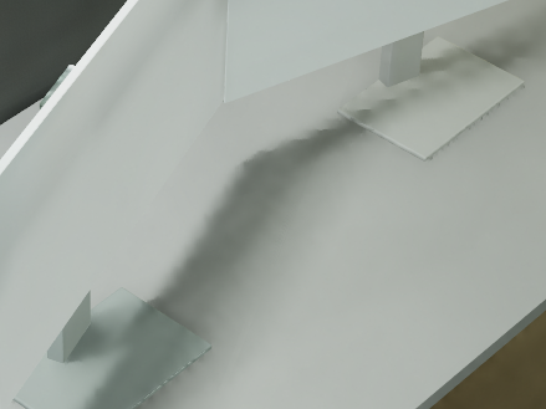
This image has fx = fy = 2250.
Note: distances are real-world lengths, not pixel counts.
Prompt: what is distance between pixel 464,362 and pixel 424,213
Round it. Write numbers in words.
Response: Twenty-nine centimetres.

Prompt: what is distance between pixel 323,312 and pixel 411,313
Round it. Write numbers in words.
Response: Eleven centimetres.

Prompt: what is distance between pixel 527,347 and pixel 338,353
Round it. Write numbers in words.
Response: One hundred eleven centimetres.

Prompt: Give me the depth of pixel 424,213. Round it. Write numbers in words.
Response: Three hundred ten centimetres.

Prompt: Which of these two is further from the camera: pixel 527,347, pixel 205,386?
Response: Pixel 527,347.

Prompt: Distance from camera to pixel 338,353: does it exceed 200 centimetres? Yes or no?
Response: Yes.

